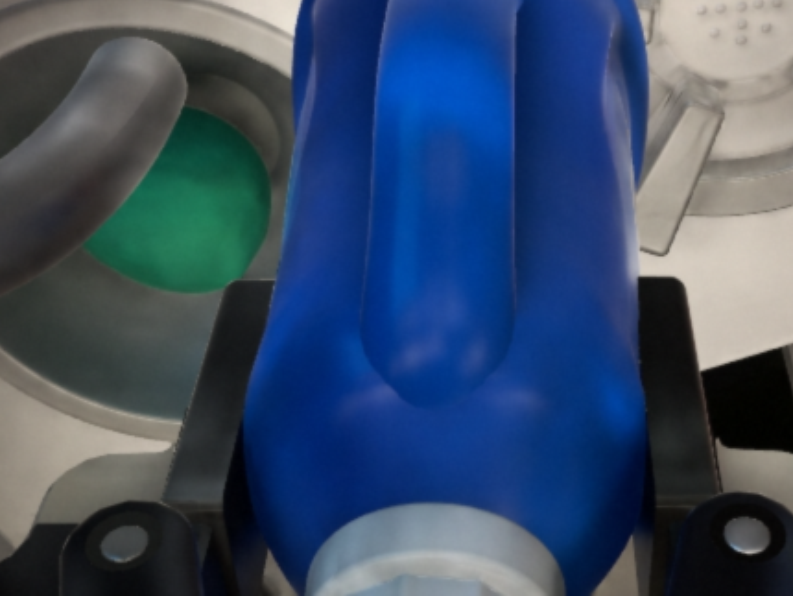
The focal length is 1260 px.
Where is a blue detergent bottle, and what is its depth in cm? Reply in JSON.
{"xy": [480, 314], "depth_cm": 11.6}
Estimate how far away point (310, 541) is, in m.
0.12
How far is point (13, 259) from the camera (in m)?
0.20
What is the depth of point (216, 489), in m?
0.12
